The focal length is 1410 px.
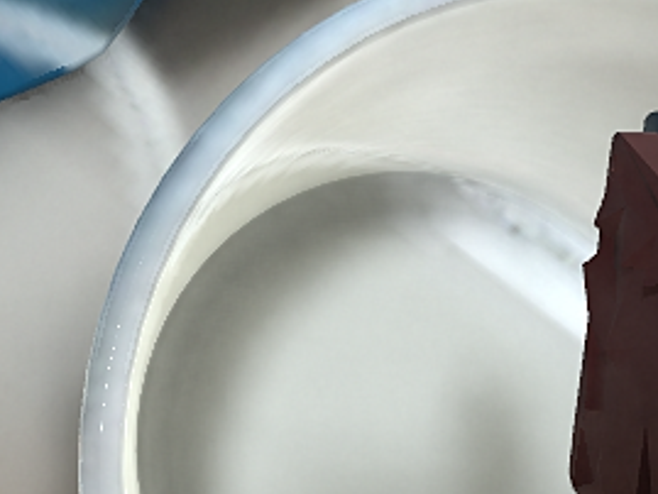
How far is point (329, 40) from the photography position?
0.361 ft

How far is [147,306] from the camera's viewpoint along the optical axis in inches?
4.21

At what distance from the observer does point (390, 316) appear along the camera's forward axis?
0.648 feet

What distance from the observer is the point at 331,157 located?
6.74 inches

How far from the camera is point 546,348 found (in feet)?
0.656

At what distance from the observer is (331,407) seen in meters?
0.195

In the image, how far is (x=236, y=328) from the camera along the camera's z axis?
195 millimetres

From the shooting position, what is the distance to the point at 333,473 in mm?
194

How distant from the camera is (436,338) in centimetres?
19.8
